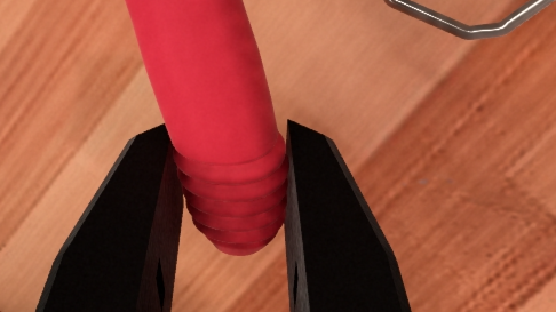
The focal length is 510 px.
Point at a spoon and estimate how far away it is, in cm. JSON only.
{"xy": [220, 140], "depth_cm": 8.7}
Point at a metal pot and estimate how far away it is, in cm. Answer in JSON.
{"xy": [469, 32], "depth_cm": 9.6}
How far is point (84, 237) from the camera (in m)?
0.076
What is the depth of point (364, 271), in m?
0.071
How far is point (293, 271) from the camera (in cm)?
9.0
